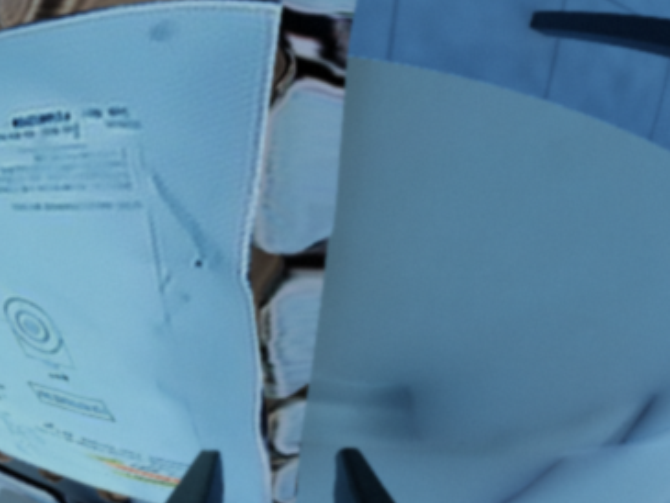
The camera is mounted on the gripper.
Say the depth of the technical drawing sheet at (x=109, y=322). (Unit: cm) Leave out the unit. 8.6
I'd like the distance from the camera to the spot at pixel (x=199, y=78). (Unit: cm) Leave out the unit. 5.8
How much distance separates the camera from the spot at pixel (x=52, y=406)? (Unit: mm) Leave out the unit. 114
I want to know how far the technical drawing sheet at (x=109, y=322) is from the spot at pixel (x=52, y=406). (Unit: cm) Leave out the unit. 7.2
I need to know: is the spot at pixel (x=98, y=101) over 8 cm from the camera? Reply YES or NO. NO
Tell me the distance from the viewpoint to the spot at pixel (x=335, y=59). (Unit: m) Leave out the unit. 0.085
